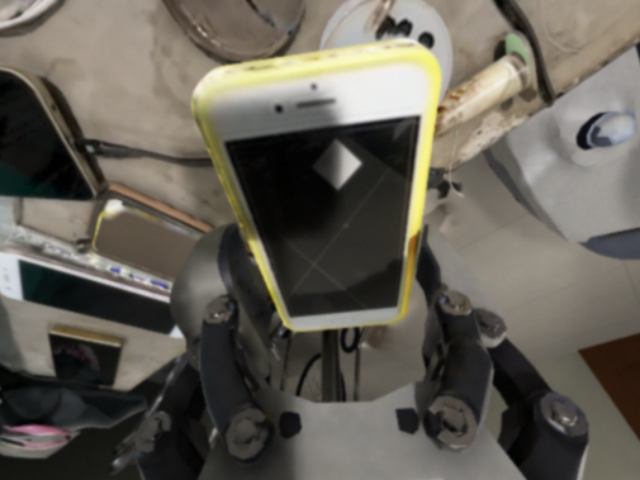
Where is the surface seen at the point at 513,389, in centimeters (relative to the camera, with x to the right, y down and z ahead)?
(5.3, 4.1, 7.5)

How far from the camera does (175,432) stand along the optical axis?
69mm

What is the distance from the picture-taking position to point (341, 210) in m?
0.11

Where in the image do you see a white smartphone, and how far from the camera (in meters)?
[34,280], 0.225 meters

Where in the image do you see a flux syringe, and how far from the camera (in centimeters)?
(499, 74), 12.9 centimeters

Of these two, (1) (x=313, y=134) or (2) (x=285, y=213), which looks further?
(2) (x=285, y=213)

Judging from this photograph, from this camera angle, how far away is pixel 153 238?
0.20 metres

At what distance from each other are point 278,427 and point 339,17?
157mm

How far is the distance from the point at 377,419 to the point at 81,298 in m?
0.29

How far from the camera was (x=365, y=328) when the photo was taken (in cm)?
122.8

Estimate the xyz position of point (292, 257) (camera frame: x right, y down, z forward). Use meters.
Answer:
(-0.013, 0.008, 0.126)

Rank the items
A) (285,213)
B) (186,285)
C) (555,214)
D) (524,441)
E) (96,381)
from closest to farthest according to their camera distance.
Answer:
(524,441)
(186,285)
(285,213)
(96,381)
(555,214)

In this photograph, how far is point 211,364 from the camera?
0.07m

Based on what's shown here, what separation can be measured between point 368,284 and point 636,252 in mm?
730

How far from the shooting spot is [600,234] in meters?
0.51

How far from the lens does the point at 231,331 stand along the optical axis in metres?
0.08

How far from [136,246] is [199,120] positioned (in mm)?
169

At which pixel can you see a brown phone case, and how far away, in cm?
(159,231), 20.0 cm

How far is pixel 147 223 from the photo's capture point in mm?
194

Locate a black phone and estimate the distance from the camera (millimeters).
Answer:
[12, 115], 136 millimeters

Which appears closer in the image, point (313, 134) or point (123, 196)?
point (313, 134)
